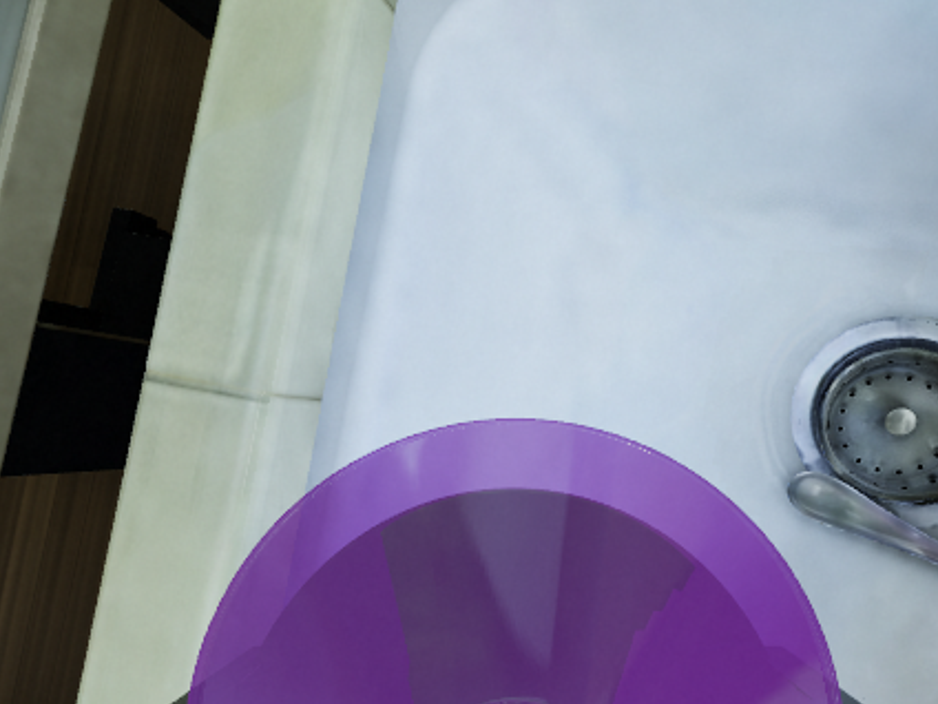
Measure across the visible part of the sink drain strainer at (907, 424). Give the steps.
True size ≈ 8.3 cm
Opposite edges: (907, 347), (907, 501)
Size in the image = 501 - 347 = 154 px
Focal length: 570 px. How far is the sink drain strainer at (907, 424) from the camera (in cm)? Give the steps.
Depth = focal length * true size / size in the image = 570 * 8.3 / 154 = 30.7 cm
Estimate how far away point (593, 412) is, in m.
0.354
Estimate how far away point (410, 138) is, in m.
0.222
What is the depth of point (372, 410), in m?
0.220
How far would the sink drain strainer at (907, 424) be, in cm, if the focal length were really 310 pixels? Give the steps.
Depth = focal length * true size / size in the image = 310 * 8.3 / 154 = 16.7 cm
